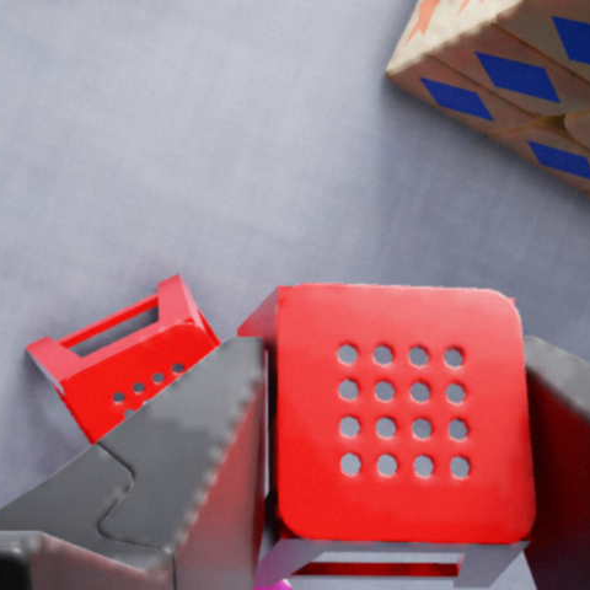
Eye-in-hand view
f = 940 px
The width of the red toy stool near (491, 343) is 26 millimetres.
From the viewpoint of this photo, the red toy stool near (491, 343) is 94 millimetres away.
